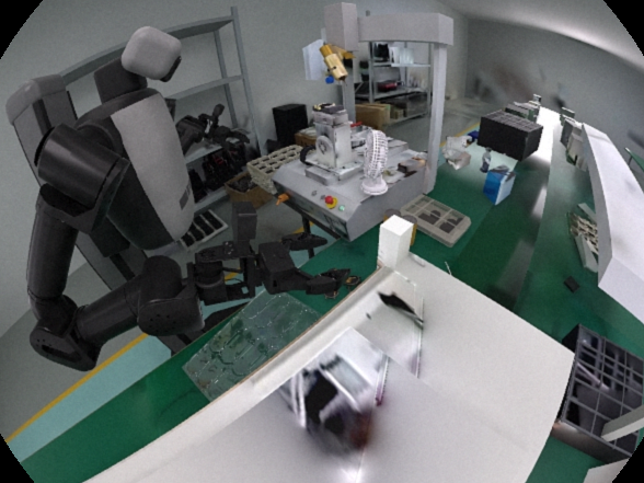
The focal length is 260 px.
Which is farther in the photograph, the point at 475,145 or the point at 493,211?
the point at 475,145

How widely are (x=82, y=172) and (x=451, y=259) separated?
0.917m

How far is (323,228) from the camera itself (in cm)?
95.6

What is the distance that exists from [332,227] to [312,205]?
0.104m

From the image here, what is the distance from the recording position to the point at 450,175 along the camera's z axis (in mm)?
1171

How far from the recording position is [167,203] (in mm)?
441

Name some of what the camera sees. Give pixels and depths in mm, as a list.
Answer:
- rectangular container (439, 214): 826 mm
- machine carriage (335, 148): 832 mm
- white desk fan (372, 185): 810 mm
- blue-white box (505, 181): 894 mm

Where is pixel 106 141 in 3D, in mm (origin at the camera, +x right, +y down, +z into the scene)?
(-321, -151, 269)

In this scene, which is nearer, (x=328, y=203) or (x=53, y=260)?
(x=53, y=260)

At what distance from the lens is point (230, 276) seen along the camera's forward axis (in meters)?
1.816

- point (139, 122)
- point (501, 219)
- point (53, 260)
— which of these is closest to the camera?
point (53, 260)

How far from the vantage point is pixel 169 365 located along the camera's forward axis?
22.01 inches

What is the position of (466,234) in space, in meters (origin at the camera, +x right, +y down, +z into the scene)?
(0.525, -0.026, 0.838)

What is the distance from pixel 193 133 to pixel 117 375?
162.8 cm

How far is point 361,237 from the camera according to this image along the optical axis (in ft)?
2.882

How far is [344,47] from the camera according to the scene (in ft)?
2.593

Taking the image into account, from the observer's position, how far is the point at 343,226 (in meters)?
0.804

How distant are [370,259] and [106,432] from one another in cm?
96.8
